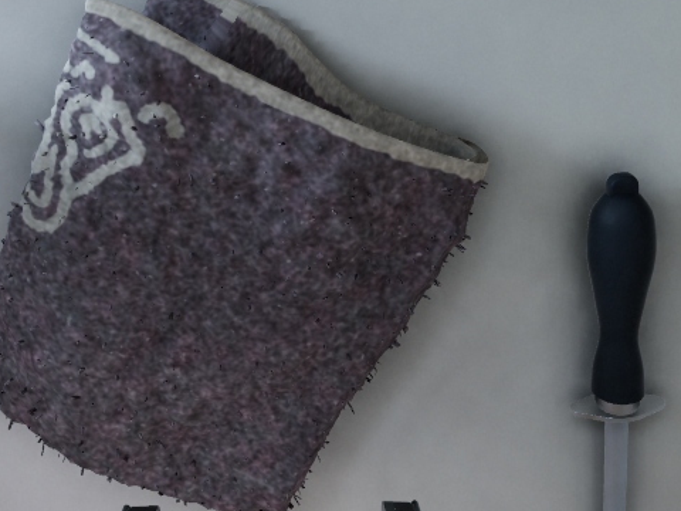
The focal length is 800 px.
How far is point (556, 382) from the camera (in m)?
0.36
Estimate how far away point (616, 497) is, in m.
0.36
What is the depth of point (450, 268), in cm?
34.0
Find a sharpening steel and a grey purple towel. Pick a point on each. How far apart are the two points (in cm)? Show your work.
Sharpening steel: at (613, 236), depth ≈ 30.8 cm
Grey purple towel: at (112, 325), depth ≈ 30.2 cm
Gap in the image plane ≈ 19.4 cm
Depth gap = 30.8 - 30.2 = 0.6 cm
Total distance = √(gap in the image plane² + depth gap²) = √(19.4² + 0.6²) = 19.4 cm
